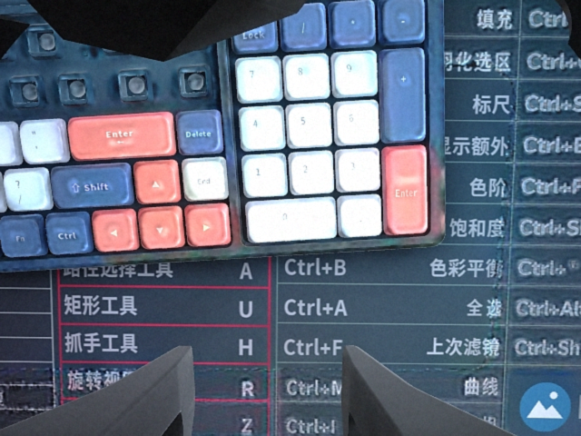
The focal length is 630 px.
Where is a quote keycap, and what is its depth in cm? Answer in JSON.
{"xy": [38, 142], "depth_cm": 24.8}
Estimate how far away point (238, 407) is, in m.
0.285
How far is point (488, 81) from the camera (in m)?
0.270
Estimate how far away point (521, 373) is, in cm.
28.3
